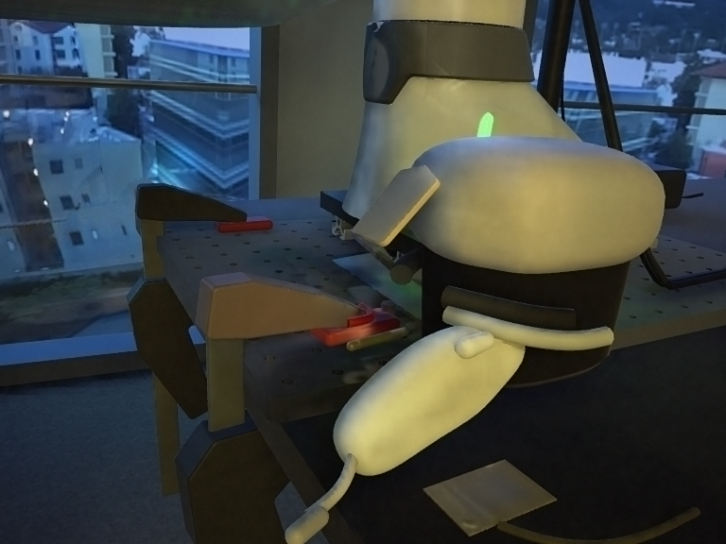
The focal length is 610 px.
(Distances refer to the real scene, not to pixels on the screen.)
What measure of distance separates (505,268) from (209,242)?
30.0 centimetres

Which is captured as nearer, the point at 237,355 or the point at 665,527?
the point at 665,527

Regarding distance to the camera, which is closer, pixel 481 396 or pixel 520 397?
pixel 481 396

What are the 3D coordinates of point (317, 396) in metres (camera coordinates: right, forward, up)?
(-0.021, 0.277, -0.056)

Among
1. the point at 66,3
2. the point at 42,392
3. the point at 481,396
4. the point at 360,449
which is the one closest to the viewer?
the point at 360,449

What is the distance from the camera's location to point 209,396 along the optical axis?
298mm

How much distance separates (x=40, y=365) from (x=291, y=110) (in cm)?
116.7

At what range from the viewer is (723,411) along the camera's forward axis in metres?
0.304

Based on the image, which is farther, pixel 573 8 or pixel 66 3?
pixel 573 8

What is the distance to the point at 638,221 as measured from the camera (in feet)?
0.877

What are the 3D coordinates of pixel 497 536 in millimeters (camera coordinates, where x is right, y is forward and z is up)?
(47, 212, -92)

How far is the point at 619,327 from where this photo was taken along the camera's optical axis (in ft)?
1.208

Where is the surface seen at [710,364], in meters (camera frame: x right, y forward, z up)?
(0.201, 0.356, -0.053)

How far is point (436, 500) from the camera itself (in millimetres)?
228

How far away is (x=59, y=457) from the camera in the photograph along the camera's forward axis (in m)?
1.638

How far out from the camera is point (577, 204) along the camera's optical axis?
0.248 metres

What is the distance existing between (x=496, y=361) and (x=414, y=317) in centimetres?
11.8

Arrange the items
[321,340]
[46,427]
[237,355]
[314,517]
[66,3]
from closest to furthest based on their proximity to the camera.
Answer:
[314,517] → [237,355] → [321,340] → [66,3] → [46,427]

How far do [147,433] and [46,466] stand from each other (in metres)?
0.268

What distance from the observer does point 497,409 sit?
294 millimetres

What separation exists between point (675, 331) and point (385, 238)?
237 millimetres

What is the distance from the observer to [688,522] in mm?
225

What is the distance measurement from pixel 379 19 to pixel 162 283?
0.270 m
